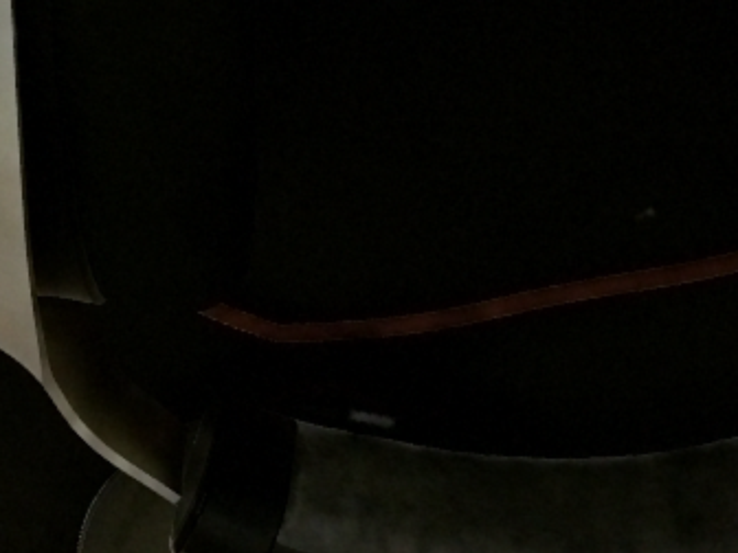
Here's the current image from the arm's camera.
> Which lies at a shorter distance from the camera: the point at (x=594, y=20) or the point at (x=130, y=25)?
It's the point at (x=130, y=25).
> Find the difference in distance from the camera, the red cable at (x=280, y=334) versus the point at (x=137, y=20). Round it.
Something like 12 centimetres.
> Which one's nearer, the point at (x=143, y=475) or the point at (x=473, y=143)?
That would be the point at (x=143, y=475).
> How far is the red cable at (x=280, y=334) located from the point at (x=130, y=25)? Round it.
They're about 13 centimetres apart.
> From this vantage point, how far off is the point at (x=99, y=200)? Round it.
Depth: 14 centimetres.
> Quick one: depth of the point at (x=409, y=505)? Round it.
Approximately 21 centimetres.
